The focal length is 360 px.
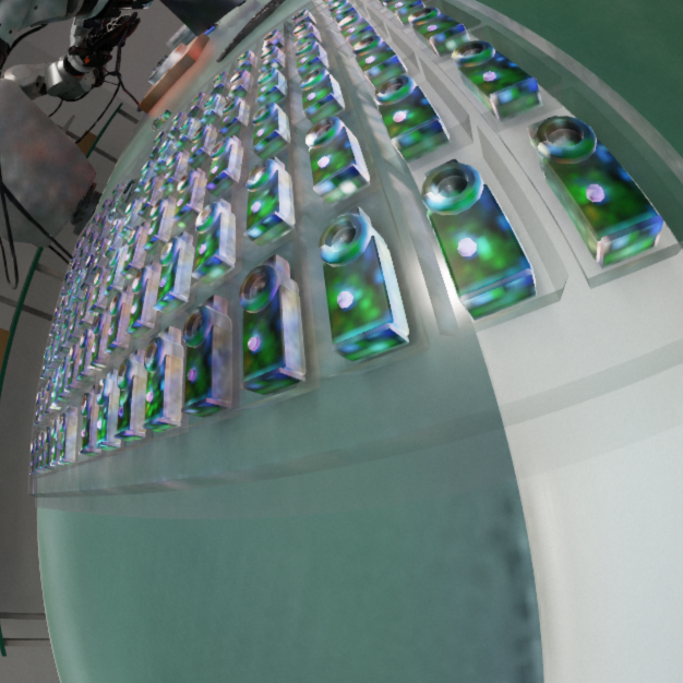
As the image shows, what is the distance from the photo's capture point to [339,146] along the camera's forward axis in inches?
3.29

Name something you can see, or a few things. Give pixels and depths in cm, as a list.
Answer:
- clear component tray [537,208]: 4.9 cm
- orange-brown square slab [183,61]: 37.9 cm
- tweezers [263,14]: 24.9 cm

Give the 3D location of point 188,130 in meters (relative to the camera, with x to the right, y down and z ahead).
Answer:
(-0.093, -0.131, 0.181)

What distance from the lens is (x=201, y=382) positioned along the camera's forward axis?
0.277 feet

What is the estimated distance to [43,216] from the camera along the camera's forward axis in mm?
379

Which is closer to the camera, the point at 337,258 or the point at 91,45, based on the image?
the point at 337,258

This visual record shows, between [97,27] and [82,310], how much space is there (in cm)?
53.0

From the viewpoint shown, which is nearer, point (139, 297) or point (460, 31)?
point (460, 31)

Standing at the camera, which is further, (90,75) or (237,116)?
(90,75)

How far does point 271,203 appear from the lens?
92 millimetres

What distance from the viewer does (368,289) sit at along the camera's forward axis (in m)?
0.064

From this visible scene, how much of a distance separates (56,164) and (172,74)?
0.222 meters

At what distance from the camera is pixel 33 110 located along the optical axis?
0.327 meters

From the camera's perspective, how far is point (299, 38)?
0.465 feet

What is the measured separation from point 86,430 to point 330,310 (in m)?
0.135

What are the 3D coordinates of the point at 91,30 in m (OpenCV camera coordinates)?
(-0.364, -0.464, 0.292)

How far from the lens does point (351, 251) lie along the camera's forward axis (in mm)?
67

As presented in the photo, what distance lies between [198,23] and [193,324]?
2.016 feet
